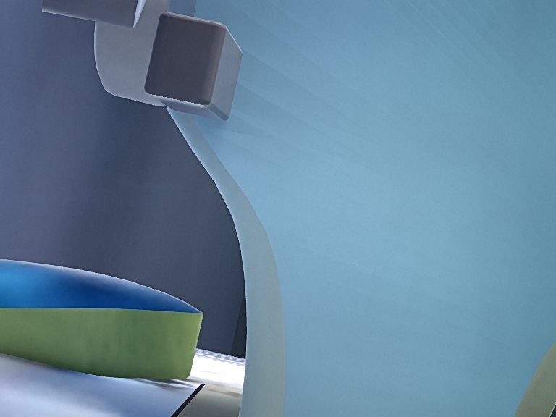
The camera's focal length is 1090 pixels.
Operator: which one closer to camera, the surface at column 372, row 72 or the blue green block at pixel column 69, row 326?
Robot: the surface at column 372, row 72
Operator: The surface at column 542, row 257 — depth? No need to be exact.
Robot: 17 inches
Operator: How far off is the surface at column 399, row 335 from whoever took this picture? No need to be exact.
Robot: 17 inches
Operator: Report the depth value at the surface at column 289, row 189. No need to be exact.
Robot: 17 inches
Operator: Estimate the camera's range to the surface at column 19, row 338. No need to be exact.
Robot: 21 inches
